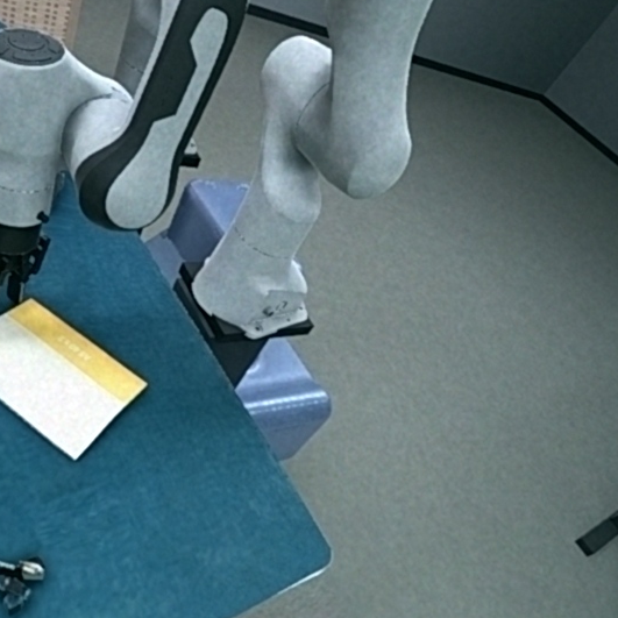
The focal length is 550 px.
1. Please report the distance between the lens and the point at (257, 596). Tell me briefly.
0.611 m from the camera.
2. Depth estimate for the dark angular chunks at pixel (19, 591), please. Tell me briefly.
It's roughly 0.464 m from the lens.
3. What's farther from the viewpoint: the point at (165, 328) or the point at (189, 126)? Tell me briefly.
The point at (165, 328) is deeper.
4. Measure how far the point at (288, 484) and the dark angular chunks at pixel (19, 591) are from each other. Tell me briefly.
0.388 m or so.
5. How far from the camera would you say the point at (80, 324) is? Tell me briefly.
Around 0.776 m.
